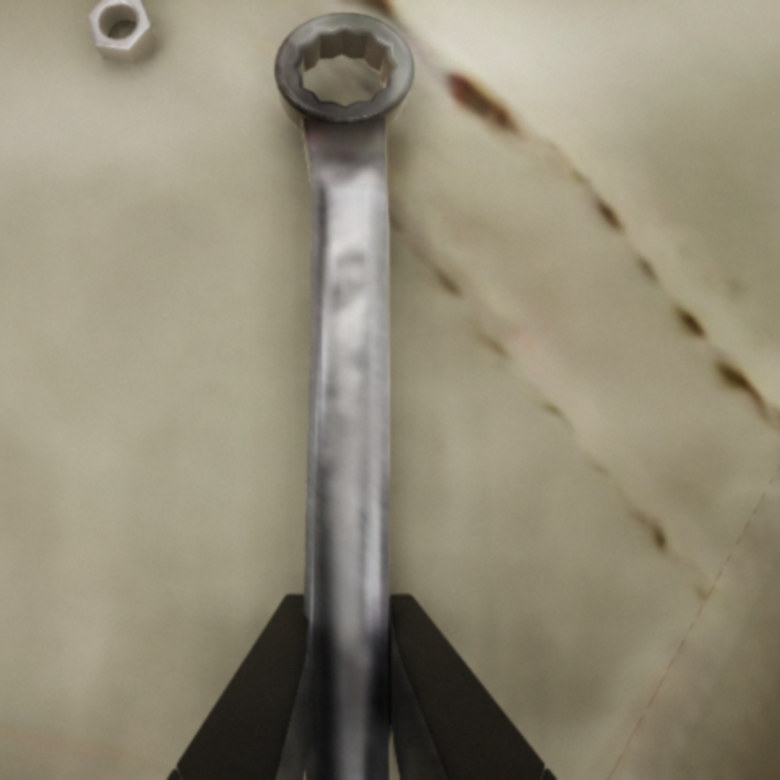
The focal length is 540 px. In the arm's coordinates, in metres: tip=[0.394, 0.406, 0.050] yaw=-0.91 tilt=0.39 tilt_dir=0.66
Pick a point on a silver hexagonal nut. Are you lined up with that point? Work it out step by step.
Silver hexagonal nut: at (145, 38)
Where the gripper would land: (337, 573)
Error right in the picture ≈ -0.038 m
Error up in the picture ≈ 0.108 m
Picture right, in the arm's axes = (cos(yaw), sin(yaw)) = (cos(-0.91), sin(-0.91)) = (0.614, -0.790)
Picture up, in the arm's axes = (-sin(yaw), cos(yaw)) = (0.790, 0.614)
Move = error right × picture right + error up × picture up = -0.038 × (0.614, -0.790) + 0.108 × (0.790, 0.614) = (0.062, 0.096) m
Goal = tip + move = (0.394, 0.406) + (0.062, 0.096) = (0.456, 0.502) m
Length of the move = √(0.062² + 0.096²) = 0.114 m
Lined up (within 0.02 m)? 0.114 ≥ 0.02, so no
